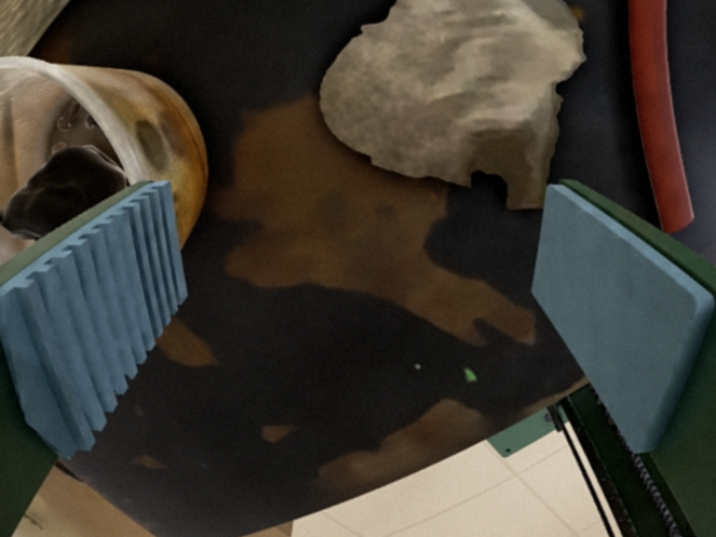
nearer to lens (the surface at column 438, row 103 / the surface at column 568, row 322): The surface at column 568, row 322
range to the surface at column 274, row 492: 28.1 cm
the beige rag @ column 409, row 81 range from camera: 15.2 cm
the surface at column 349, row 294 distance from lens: 21.6 cm
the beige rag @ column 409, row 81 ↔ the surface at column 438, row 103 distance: 1.3 cm
